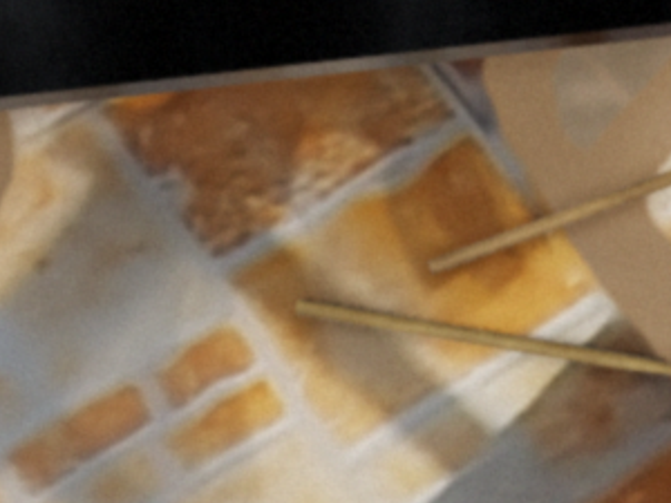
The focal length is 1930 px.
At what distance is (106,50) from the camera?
737 mm

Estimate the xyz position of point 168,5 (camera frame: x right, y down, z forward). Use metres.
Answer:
(-0.063, -0.094, 0.745)

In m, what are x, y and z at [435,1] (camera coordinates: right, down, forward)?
(0.038, -0.094, 0.727)

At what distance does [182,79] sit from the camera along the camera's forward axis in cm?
72.6

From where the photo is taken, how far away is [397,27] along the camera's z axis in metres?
0.72

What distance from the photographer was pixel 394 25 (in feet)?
2.37

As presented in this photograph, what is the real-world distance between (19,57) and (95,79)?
33 millimetres

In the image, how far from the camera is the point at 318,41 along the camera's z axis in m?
0.72

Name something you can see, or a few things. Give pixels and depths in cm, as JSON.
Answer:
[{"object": "thin brown stick", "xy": [486, 340], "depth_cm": 79.8}]

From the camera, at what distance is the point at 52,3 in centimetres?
75.4

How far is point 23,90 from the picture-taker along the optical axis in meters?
0.73

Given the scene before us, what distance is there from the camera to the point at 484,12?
2.365 ft

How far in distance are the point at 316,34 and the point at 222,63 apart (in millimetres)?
37
